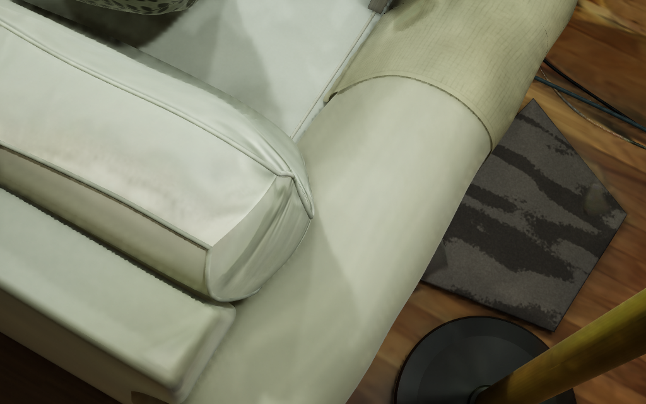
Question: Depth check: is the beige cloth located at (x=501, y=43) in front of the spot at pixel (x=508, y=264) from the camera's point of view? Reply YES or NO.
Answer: YES

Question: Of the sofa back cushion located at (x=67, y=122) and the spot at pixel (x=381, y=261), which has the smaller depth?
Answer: The sofa back cushion located at (x=67, y=122), it seems.

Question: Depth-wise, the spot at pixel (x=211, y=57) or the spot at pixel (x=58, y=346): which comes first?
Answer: The spot at pixel (x=58, y=346), I think.

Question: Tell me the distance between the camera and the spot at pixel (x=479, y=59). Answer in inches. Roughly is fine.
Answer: About 46 inches from the camera.

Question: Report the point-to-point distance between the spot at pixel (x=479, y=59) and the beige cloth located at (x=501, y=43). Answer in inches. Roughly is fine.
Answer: Straight line: 2 inches.

